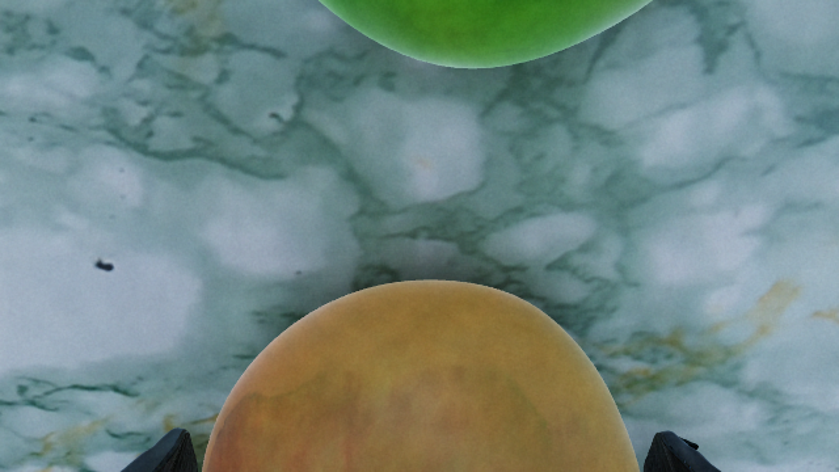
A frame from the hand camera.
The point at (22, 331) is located 0.096 meters from the end effector's fingertips.
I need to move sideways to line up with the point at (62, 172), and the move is 0.076 meters to the left.
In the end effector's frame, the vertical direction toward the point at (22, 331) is up.
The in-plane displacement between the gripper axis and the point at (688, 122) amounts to 0.055 meters to the right and 0.061 meters up.
